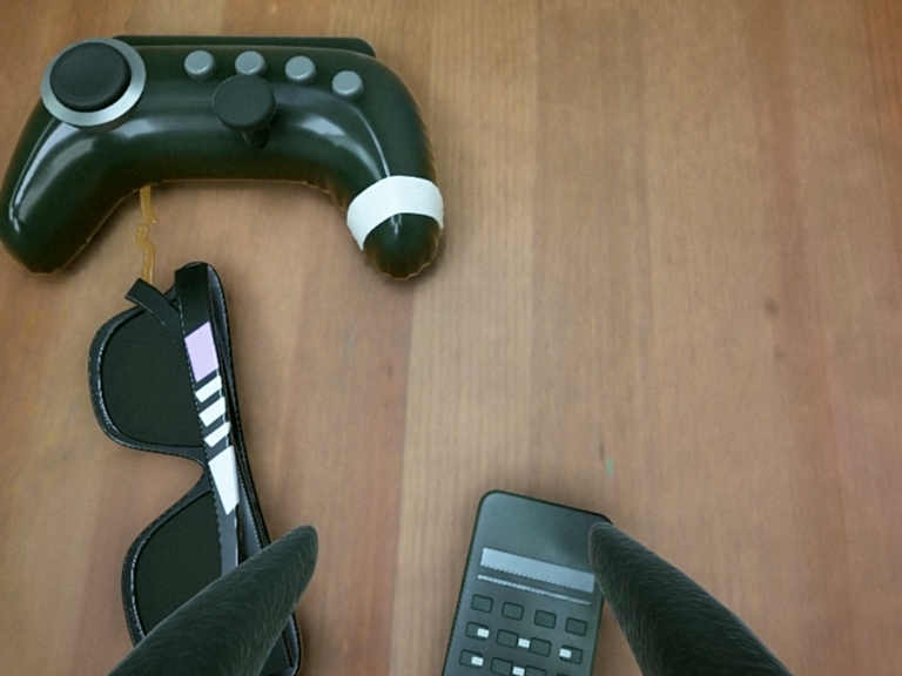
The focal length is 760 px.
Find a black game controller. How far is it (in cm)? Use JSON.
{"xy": [114, 129], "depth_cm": 27.0}
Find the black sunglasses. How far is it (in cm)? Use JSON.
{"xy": [162, 366], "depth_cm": 26.9}
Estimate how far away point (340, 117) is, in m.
0.267
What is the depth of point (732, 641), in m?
0.122
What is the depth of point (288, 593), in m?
0.162
